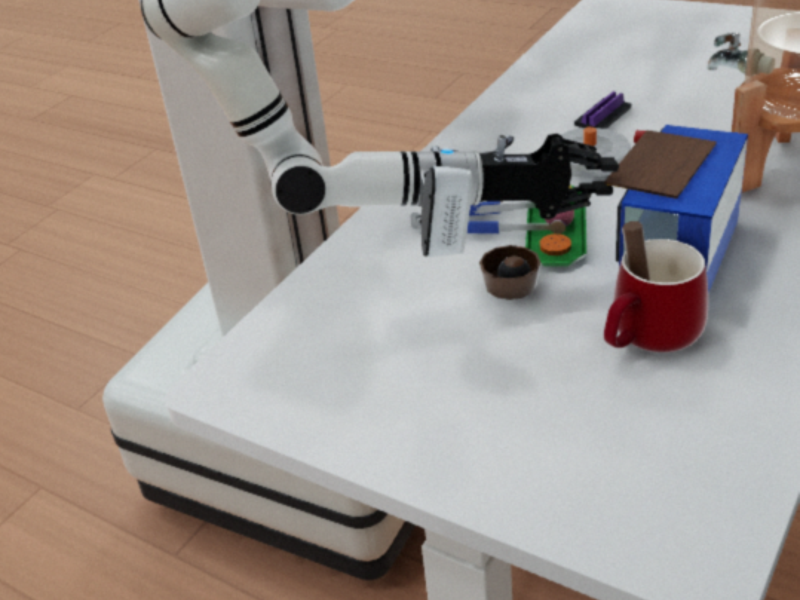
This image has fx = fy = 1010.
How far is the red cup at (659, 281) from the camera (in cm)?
104.6
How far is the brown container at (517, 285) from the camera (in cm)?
110.0
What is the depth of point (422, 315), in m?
1.124
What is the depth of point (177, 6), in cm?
93.5
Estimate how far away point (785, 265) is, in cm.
111.1
